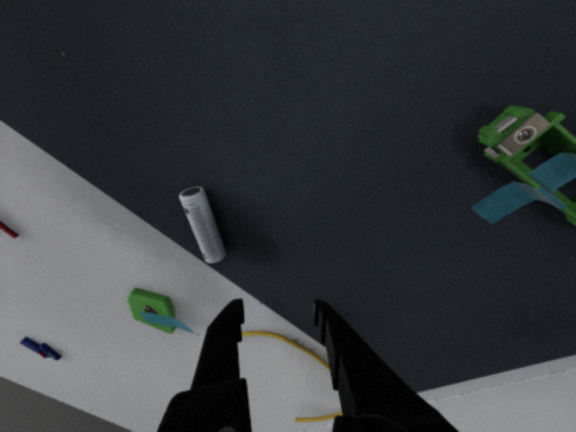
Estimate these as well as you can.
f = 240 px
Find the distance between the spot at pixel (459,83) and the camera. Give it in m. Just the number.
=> 0.096
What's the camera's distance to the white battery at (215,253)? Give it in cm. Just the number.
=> 15.2
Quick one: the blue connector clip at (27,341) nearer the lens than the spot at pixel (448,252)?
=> nope
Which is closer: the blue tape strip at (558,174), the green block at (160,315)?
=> blue tape strip
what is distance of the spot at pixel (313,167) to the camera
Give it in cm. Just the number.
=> 12.5
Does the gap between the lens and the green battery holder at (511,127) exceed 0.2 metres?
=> nope
